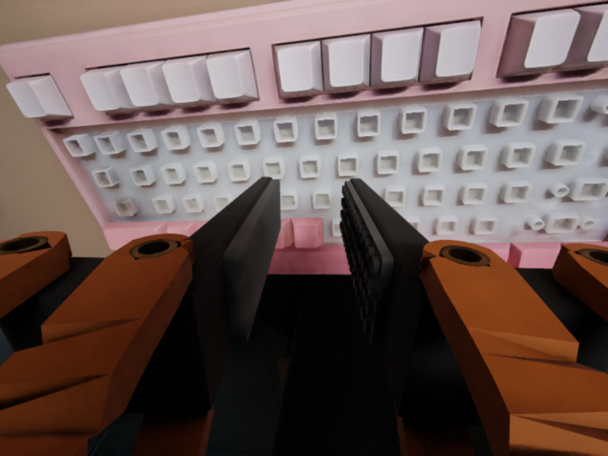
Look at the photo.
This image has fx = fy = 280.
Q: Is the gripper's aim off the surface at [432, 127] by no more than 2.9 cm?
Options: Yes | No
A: No
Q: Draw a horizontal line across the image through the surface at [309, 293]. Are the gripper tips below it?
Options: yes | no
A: no
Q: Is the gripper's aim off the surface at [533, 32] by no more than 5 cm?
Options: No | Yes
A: No
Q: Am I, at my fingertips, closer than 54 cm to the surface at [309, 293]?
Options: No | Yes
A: Yes
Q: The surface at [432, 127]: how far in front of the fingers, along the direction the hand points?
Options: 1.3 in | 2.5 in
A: 1.3 in
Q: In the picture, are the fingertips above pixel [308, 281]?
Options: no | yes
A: yes
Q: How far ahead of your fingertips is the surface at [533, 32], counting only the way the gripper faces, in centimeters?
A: 0.6 cm
